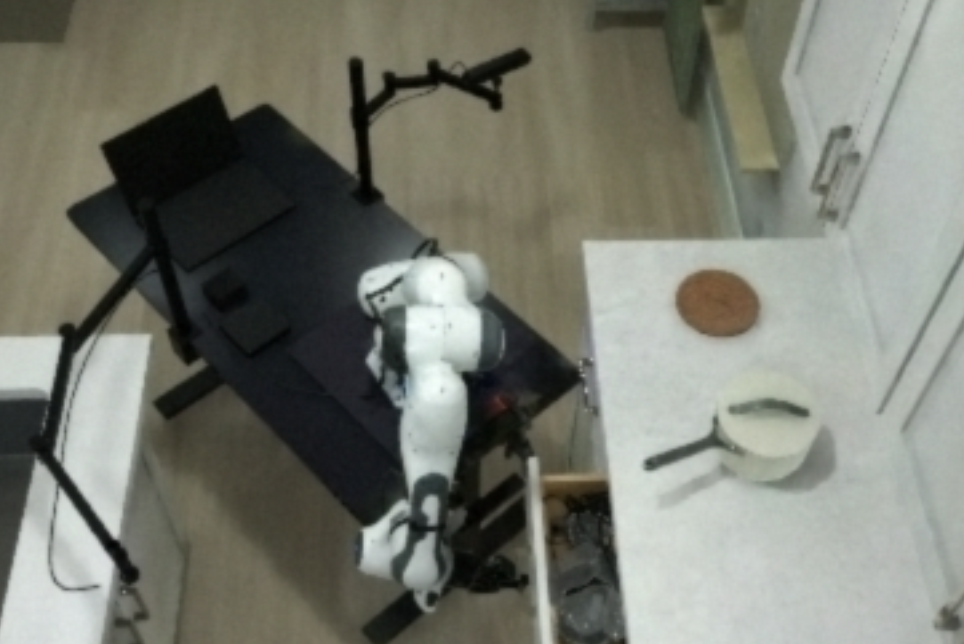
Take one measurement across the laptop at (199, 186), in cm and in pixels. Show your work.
True size ~ 35.3 cm
Endpoints: (157, 115), (234, 245)
Apparent size = sqrt((234 - 157)**2 + (245 - 115)**2) = 151 px
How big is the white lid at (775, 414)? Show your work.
True size ~ 20.2 cm
Endpoints: (716, 414), (819, 414)
Apparent size = 819 - 716 = 103 px
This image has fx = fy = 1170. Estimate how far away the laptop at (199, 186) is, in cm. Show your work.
Distance = focal length * true size / apparent size = 1170 * 35.3 / 151 = 273.5 cm
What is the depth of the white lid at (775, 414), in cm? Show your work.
Distance = focal length * true size / apparent size = 1170 * 20.2 / 103 = 229.5 cm
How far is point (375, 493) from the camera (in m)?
2.434
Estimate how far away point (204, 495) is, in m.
3.273
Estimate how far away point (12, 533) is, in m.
2.403
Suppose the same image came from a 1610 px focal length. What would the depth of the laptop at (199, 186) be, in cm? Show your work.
Distance = focal length * true size / apparent size = 1610 * 35.3 / 151 = 376.4 cm
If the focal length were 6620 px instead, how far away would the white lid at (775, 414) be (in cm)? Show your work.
Distance = focal length * true size / apparent size = 6620 * 20.2 / 103 = 1298.3 cm
